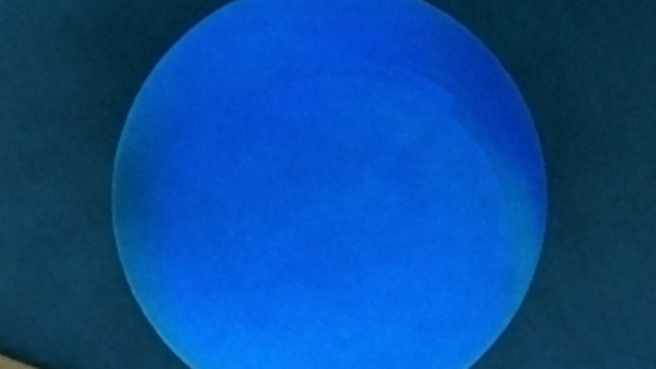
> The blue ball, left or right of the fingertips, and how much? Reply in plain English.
1.0 cm right to line up with the blue ball.
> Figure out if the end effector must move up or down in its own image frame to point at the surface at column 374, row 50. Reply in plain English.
Shift up.
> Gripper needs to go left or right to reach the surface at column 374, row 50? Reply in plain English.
I'd say right.
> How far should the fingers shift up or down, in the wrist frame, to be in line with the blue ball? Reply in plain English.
Move 0.5 cm up.
